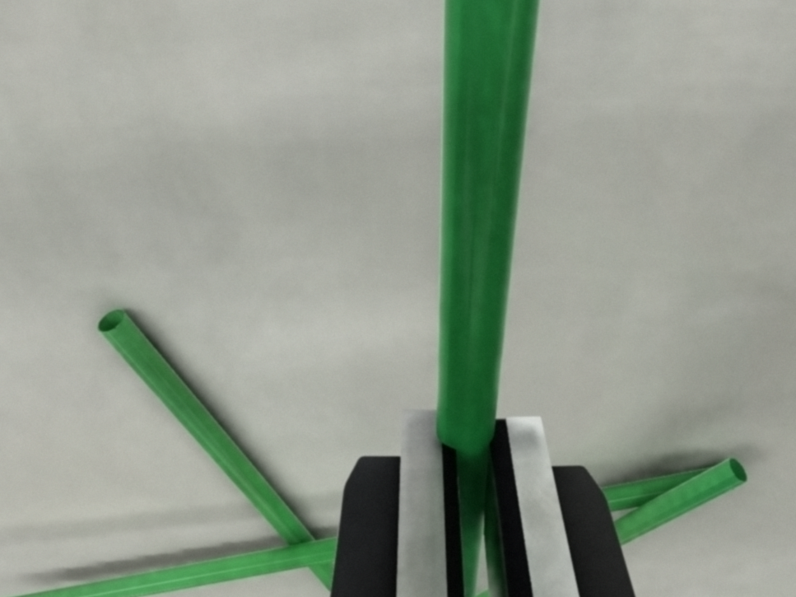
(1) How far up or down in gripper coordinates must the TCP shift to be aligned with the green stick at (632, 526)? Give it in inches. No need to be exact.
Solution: down: 4
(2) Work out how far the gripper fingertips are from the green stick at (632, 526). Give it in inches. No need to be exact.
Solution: 6
